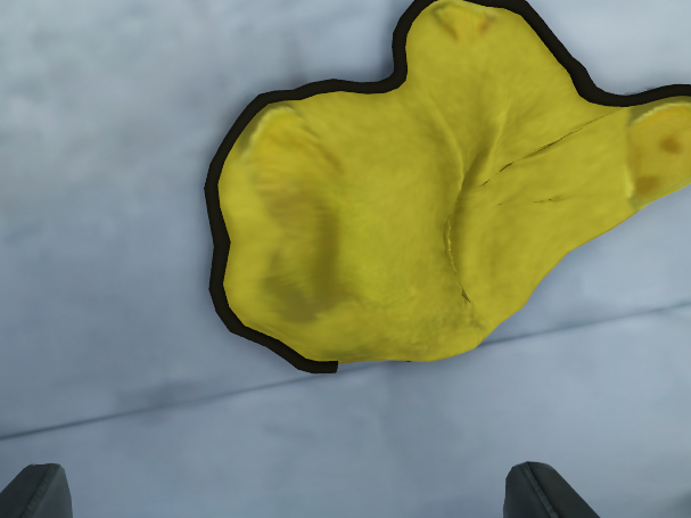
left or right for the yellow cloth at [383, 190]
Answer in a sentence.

Horizontally, the yellow cloth is offset from the gripper to the right.

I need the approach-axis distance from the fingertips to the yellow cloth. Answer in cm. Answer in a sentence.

Ignoring sideways offset, the yellow cloth is ahead of the fingertips along the gripper's axis by 21.2 cm.

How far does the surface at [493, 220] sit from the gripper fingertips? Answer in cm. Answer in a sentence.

The gap from the gripper tips to the surface at [493, 220] is around 25.1 cm.

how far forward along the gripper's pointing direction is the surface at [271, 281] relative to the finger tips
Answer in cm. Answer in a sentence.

The approach depth from the fingertips to the surface at [271, 281] is about 20.1 cm.

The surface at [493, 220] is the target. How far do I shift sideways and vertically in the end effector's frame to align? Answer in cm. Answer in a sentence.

The in-plane displacement from the gripper axis to the surface at [493, 220] amounts to 9.9 cm right and 9.1 cm down.

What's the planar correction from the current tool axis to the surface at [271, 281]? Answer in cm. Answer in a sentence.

The in-plane displacement from the gripper axis to the surface at [271, 281] amounts to 0.6 cm left and 11.8 cm down.

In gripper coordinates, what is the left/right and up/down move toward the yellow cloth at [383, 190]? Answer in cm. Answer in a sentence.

Aligning the claw with the yellow cloth at [383, 190] in the end effector's frame takes 4.5 cm right and 7.4 cm down.

